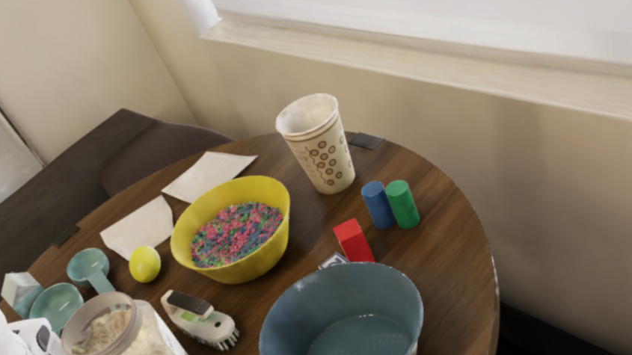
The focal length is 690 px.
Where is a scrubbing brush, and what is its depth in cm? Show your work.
Location: (192, 323)
Edges: (162, 296), (232, 341)
Size in pixels = √((232 - 162)² + (341 - 296)²) = 83 px
Actual size ≈ 10.4 cm
Distance = focal length × actual size / size in pixels = 690 × 10.4 / 83 = 86.5 cm
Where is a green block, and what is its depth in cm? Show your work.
Location: (396, 201)
Edges: (394, 181), (411, 227)
Size in pixels = √((411 - 394)² + (227 - 181)²) = 49 px
Actual size ≈ 6.4 cm
Distance = focal length × actual size / size in pixels = 690 × 6.4 / 49 = 90.1 cm
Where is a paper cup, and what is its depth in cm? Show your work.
Location: (328, 155)
Edges: (302, 97), (325, 194)
Size in pixels = √((325 - 302)² + (194 - 97)²) = 100 px
Actual size ≈ 14.2 cm
Distance = focal length × actual size / size in pixels = 690 × 14.2 / 100 = 98.0 cm
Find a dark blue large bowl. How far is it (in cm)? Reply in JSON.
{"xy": [326, 338], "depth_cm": 79.0}
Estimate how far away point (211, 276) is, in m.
0.899
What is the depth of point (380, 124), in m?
1.676
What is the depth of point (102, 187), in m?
2.023
